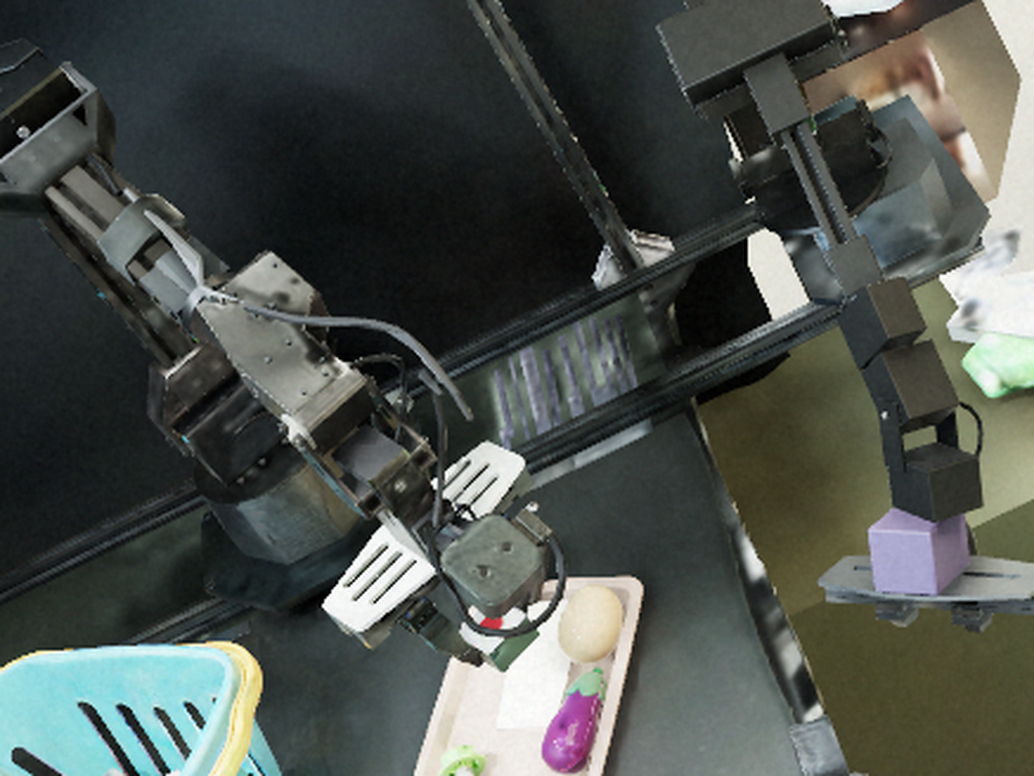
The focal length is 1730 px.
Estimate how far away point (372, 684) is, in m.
1.307
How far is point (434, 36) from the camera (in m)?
1.349
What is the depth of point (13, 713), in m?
1.272
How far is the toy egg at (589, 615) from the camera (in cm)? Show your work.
Actual span ≈ 5.7 cm
Endpoints: (589, 584), (589, 664)
Apparent span = 664 − 584 = 80 px
Distance from the camera = focal length × actual span / apparent span = 1730 × 5.7 / 80 = 123.3 cm
